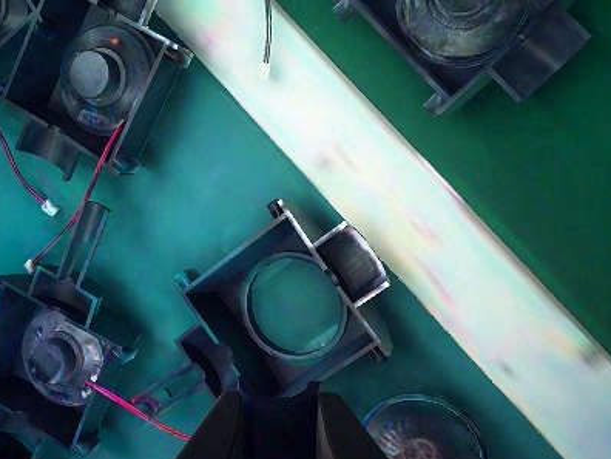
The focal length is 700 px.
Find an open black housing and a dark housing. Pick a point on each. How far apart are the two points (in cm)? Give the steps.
Open black housing: at (33, 343), depth ≈ 32.7 cm
Dark housing: at (82, 102), depth ≈ 30.3 cm
Offset across the image ≈ 10.9 cm
Depth offset = 32.7 - 30.3 = 2.4 cm
Distance = √(offset across the image² + depth offset²) = √(10.9² + 2.4²) = 11.2 cm
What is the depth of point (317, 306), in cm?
29.2
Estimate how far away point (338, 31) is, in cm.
27.6
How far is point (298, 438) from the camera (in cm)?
10.7
